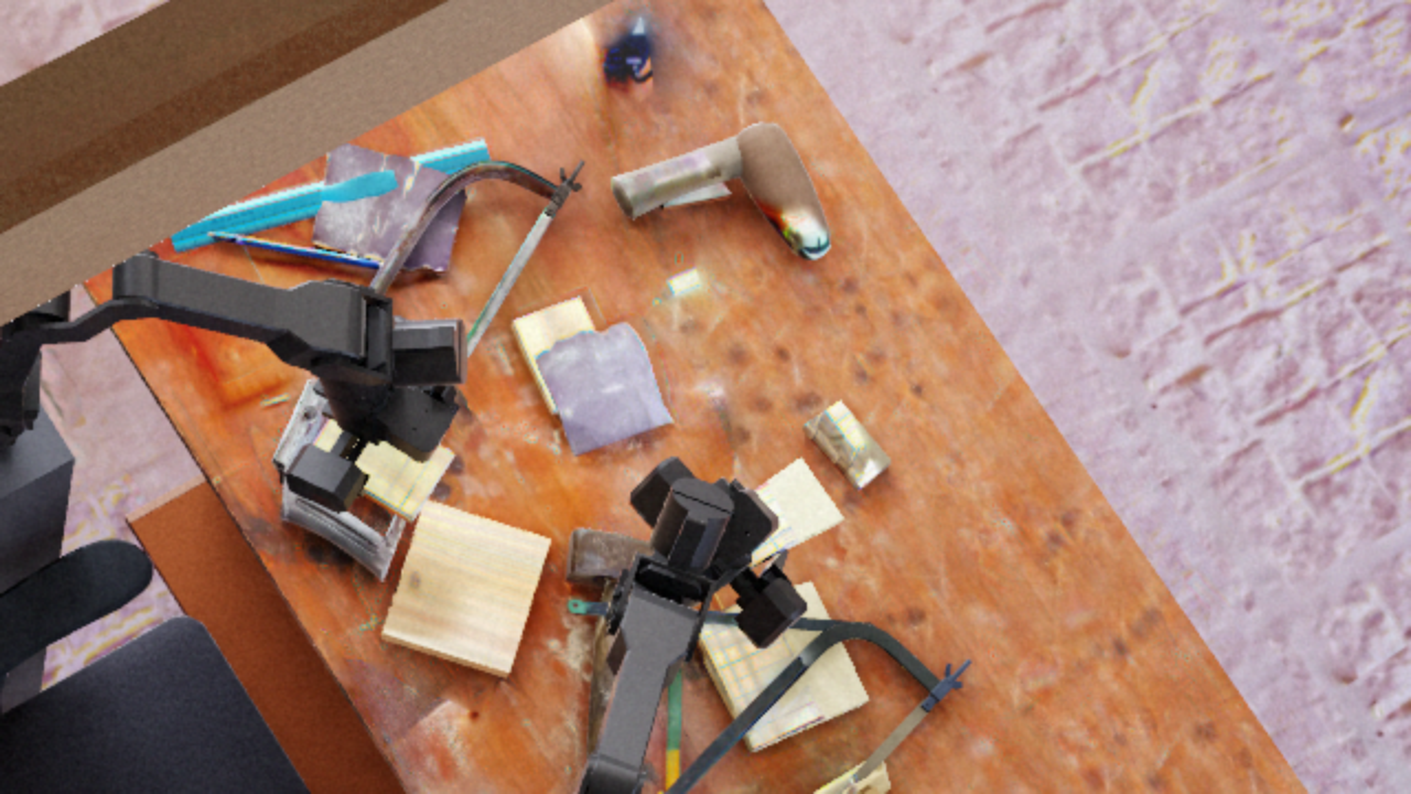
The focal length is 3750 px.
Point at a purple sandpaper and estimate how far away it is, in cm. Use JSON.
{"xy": [614, 384], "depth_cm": 352.1}
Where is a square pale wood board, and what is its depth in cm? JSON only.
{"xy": [472, 616], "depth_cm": 341.7}
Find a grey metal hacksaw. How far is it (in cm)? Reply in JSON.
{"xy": [514, 170], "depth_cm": 356.7}
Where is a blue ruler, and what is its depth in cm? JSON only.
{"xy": [311, 197], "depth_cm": 353.8}
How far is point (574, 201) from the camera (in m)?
3.595
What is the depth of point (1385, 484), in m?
4.616
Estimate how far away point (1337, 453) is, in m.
4.616
